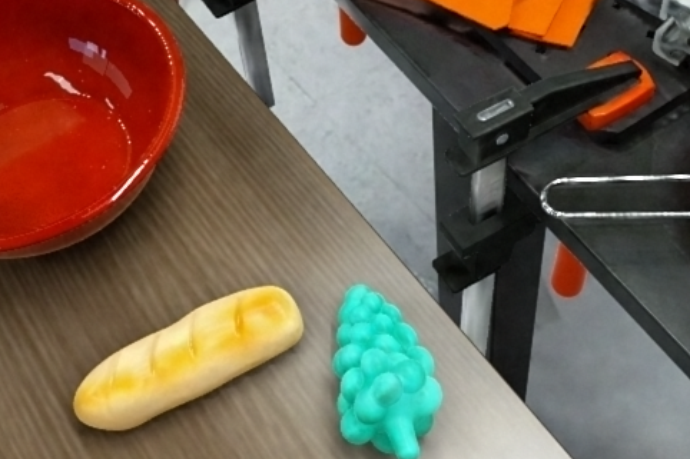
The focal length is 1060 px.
grip width for the yellow bread roll - 32 millimeters.
distance from camera to the red bowl at pixel (43, 168) - 519 millimeters.
the yellow bread roll span - 99 millimeters.
